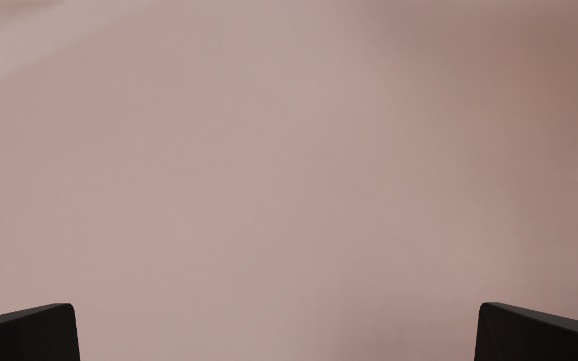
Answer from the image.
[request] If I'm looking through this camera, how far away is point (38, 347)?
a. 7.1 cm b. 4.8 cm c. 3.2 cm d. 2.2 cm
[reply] a
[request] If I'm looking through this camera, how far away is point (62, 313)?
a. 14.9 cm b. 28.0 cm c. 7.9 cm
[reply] c
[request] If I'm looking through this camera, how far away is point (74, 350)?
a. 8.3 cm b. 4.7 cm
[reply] a
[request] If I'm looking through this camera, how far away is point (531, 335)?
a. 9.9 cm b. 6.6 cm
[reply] b
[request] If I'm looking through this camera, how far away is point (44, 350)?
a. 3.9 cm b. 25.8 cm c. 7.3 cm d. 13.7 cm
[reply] c
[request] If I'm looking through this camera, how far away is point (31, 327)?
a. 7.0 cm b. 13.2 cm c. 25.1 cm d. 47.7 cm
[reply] a
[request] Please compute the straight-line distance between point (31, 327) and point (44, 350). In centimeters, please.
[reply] 0.5 cm
